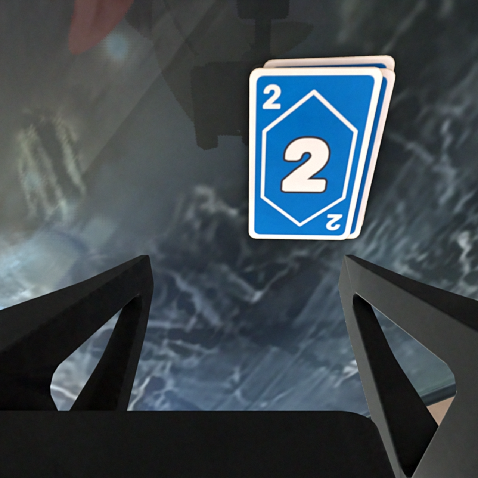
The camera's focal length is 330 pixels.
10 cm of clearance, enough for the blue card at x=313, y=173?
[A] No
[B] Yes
B
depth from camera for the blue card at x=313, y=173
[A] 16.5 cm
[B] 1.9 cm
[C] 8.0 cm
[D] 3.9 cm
A
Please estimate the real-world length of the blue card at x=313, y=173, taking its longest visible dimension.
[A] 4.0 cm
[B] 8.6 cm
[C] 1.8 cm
B
